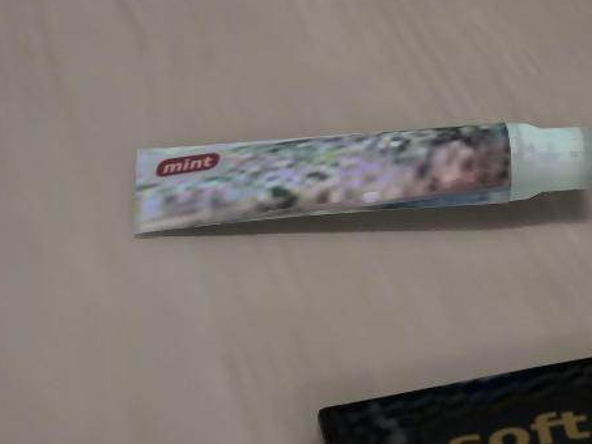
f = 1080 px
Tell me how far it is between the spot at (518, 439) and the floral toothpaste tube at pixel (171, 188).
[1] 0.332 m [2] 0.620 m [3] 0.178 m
3
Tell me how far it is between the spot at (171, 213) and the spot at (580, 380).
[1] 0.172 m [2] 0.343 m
1
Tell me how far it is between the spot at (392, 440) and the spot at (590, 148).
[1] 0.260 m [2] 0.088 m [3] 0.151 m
3
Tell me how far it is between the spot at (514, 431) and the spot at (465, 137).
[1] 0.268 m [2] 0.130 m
2
